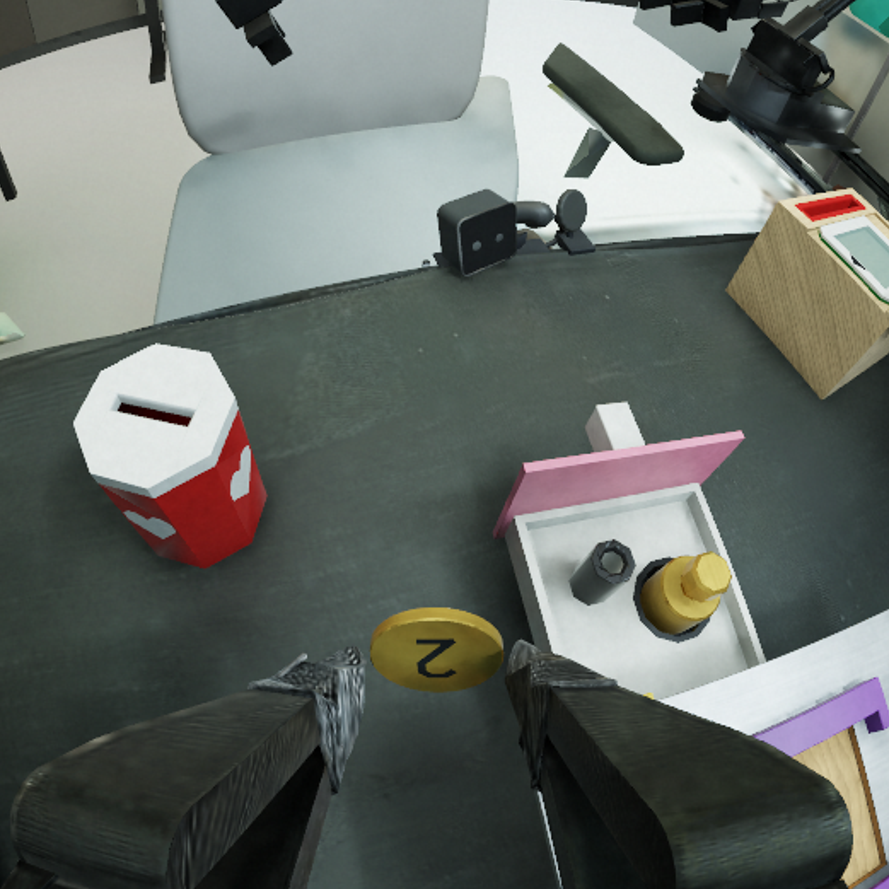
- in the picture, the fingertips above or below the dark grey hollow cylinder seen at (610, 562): below
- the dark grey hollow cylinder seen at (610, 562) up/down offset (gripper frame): down by 0.03 meters
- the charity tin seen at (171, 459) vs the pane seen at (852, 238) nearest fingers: the charity tin
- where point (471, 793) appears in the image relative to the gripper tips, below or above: below
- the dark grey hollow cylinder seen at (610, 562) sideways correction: right by 0.07 meters
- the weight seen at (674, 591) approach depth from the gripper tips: 0.11 meters
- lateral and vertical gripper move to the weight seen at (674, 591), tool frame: right by 0.10 meters / down by 0.05 meters
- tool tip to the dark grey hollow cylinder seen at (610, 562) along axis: 0.11 meters
